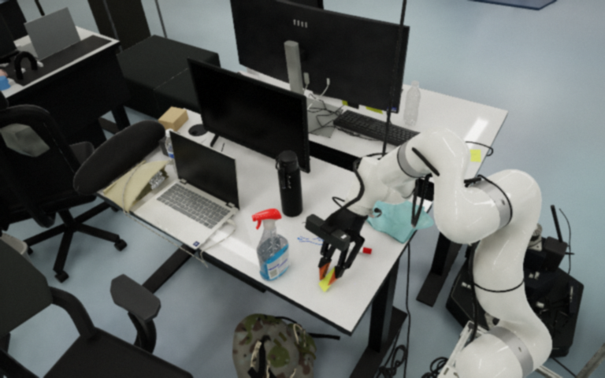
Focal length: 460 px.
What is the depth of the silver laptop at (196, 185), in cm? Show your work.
True size ≈ 33.5 cm
Edge pixels: (174, 237), (213, 148)
Size in the image = √((213 - 174)² + (237 - 148)²) = 97 px
Distance from the camera = focal length · true size / size in the image = 460 · 33.5 / 97 = 158.9 cm
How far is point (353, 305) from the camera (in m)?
1.363
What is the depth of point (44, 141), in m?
1.896
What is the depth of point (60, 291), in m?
1.560
